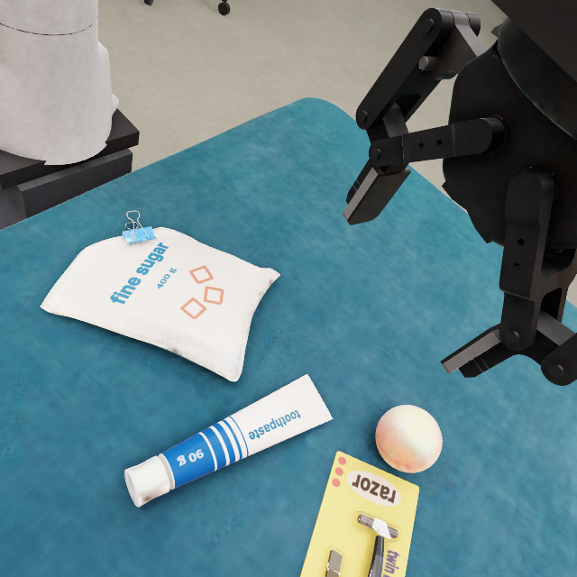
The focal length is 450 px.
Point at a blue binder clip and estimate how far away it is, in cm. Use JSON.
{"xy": [137, 238], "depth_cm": 48.4}
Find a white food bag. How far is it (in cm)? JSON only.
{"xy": [120, 290], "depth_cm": 44.1}
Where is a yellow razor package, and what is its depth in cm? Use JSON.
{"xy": [369, 516], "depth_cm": 41.2}
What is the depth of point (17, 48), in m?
0.401
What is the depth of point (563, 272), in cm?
17.1
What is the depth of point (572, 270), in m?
0.175
